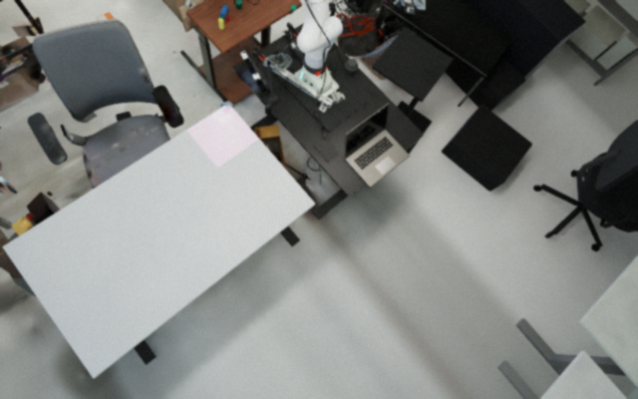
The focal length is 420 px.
ok so point <371, 29> and the grey chair located at <120, 75>, which one is further away from the camera in this shot
=> point <371, 29>
Check whether point <159, 182> lies at a greater depth than point <293, 109>.
=> No
Camera distance of the laptop located at <372, 166>, in feet? Digits only.
=> 7.4
In this picture, how far from the camera is point <360, 135>, in feet? Digits only.
=> 7.2
distance from the grey chair located at <120, 75> to point <293, 109>, in feet? Digits only.
=> 3.0
need distance point <364, 122> to the laptop located at <372, 166>
(Unit: feet) Digits only.
=> 0.9
Check whether the distance from the camera to point <364, 122> is below 12 ft.
=> Yes
